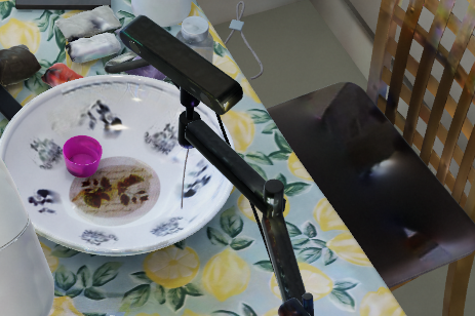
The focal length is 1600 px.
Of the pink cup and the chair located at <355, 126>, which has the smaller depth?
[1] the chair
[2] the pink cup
[2] the pink cup
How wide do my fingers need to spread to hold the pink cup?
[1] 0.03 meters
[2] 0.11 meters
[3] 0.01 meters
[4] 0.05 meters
[4] 0.05 meters
